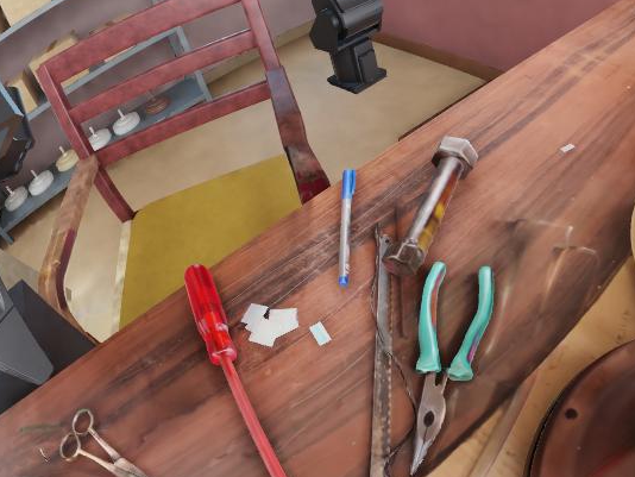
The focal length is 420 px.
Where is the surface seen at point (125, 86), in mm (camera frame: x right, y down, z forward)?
(-426, -320, 806)

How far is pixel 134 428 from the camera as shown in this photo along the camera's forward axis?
298 millimetres

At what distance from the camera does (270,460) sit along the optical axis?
24.7 cm

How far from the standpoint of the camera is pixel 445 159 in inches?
14.26

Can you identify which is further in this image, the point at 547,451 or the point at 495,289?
the point at 495,289

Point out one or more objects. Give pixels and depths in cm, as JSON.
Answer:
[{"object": "hacksaw blade", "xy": [378, 424], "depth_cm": 25.5}, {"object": "chair", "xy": [253, 201], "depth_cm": 88.0}, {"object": "green handled pliers", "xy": [423, 440], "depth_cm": 23.3}, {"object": "long red handled screwdriver", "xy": [213, 327], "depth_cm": 31.8}]

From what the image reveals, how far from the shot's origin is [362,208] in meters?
0.39

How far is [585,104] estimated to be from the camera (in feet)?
1.33

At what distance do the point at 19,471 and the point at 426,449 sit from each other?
1.199ft

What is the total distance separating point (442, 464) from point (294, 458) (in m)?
0.10

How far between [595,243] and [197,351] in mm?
342

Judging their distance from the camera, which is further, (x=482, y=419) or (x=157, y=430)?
(x=157, y=430)

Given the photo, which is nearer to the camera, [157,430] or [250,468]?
[250,468]

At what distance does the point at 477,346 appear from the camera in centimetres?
27.3

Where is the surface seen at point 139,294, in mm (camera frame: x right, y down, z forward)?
(-355, 116, 782)

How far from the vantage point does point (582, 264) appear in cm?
28.4

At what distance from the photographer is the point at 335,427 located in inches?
10.41

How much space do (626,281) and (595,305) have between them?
0.04 m
